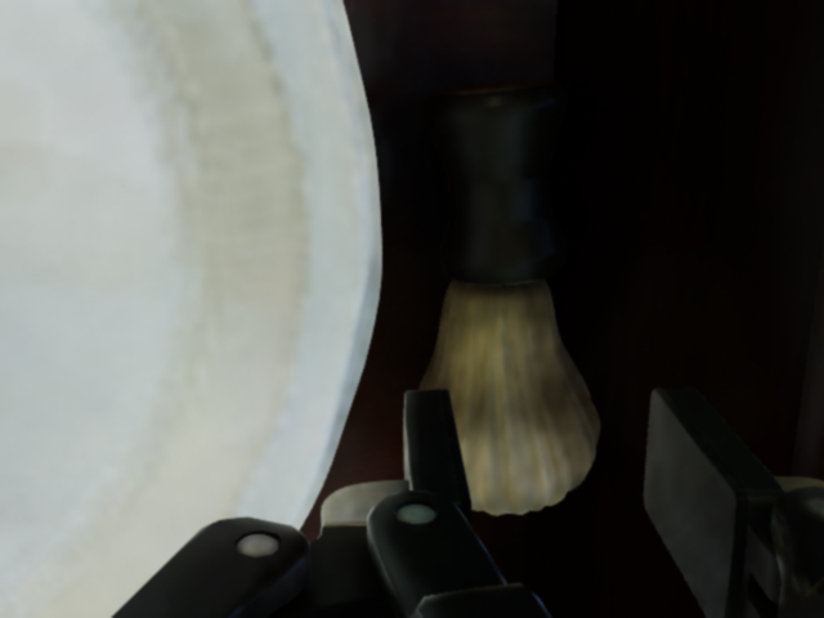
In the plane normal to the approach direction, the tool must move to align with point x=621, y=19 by 3.7 cm to the right and 5.9 cm up.
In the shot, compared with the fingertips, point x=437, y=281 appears higher.
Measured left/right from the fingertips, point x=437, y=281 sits 0.7 cm to the left.
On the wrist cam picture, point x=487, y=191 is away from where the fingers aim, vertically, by 2.1 cm up.
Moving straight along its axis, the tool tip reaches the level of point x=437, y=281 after 12.3 cm.
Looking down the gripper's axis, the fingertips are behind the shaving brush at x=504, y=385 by 8.5 cm.
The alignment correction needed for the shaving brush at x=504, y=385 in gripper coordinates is 0.7 cm to the right and 2.6 cm down.
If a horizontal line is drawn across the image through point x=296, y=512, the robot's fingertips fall above it.
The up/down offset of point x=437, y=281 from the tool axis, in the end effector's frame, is 1.1 cm down.
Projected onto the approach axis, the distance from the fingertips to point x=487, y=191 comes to 9.5 cm.
